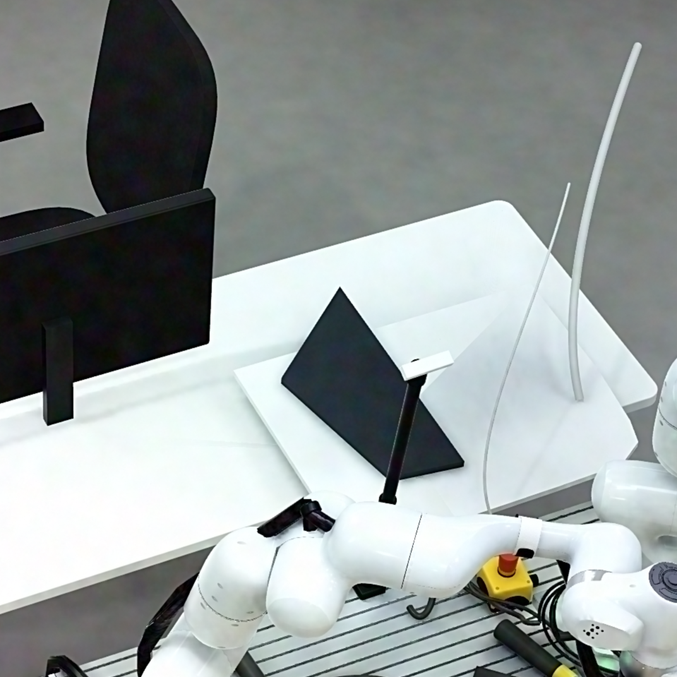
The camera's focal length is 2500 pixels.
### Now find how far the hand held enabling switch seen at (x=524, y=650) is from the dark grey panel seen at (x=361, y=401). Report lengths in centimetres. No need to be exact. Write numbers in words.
fifty-eight centimetres

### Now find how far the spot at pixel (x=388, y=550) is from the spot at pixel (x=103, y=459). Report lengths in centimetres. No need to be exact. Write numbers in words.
one hundred eighteen centimetres

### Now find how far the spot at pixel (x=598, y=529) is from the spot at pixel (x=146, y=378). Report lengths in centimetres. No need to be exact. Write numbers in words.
one hundred thirty-seven centimetres

